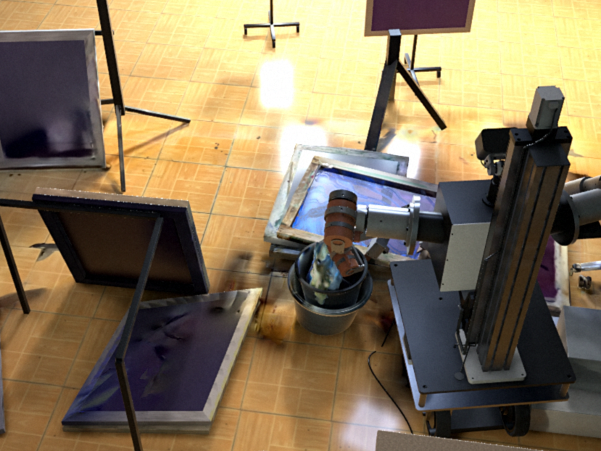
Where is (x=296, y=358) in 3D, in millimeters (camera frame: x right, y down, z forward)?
(-13, 470, 3030)

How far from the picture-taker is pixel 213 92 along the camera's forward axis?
418.4 cm

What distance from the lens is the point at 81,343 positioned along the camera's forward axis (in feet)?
10.064

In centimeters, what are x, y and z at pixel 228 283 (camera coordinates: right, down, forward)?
(-27.8, 22.1, 328.4)

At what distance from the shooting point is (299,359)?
3028mm

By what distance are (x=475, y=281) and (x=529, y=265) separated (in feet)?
1.127

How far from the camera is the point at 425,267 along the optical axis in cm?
282.2

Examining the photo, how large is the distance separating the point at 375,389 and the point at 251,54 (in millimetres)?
2147

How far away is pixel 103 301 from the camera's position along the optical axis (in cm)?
320.7

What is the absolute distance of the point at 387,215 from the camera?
2.448 metres

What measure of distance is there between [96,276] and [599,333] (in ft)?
5.925

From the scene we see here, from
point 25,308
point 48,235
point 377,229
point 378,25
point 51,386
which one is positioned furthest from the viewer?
point 378,25

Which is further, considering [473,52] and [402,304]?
[473,52]

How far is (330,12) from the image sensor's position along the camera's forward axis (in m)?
4.744

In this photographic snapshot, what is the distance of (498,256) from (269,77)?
7.450ft

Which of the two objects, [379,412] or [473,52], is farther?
[473,52]

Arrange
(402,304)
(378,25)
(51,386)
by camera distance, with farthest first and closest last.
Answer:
(378,25) → (51,386) → (402,304)

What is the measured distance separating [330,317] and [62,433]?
967 mm

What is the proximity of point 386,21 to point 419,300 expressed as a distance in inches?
69.23

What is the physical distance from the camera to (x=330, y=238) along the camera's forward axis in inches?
96.42

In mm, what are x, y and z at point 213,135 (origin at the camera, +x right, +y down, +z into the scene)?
(-402, -417, 3939)

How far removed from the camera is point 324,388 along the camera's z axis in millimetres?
2940

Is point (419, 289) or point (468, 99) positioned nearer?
point (419, 289)
